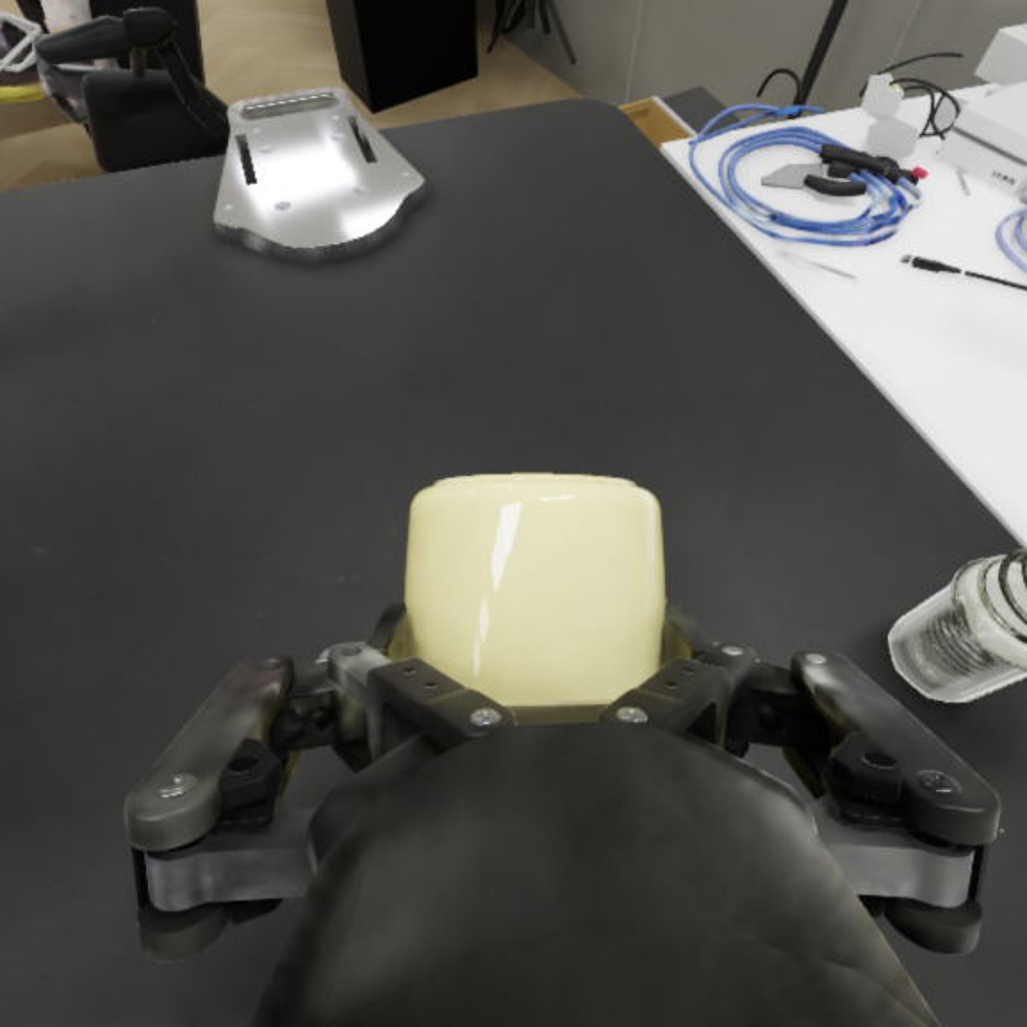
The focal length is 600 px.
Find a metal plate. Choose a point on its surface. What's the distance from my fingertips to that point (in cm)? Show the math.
Where the fingertips would meet: at (533, 624), depth ~ 20.9 cm
Metal plate: at (316, 148), depth ~ 58.6 cm
Ahead = object depth - fingertip depth = 58.6 - 20.9 = 37.7 cm
Right of the fingertips ~ -19.6 cm
Down from the fingertips ~ -39.4 cm
Distance = sqrt(ahead**2 + right**2 + down**2) = sqrt(37.7**2 + (-19.6)**2 + (-39.4)**2) = 57.9 cm
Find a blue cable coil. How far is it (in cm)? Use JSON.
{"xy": [878, 184], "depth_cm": 61.4}
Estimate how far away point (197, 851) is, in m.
0.096
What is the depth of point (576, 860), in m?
0.052
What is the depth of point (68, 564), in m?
0.364
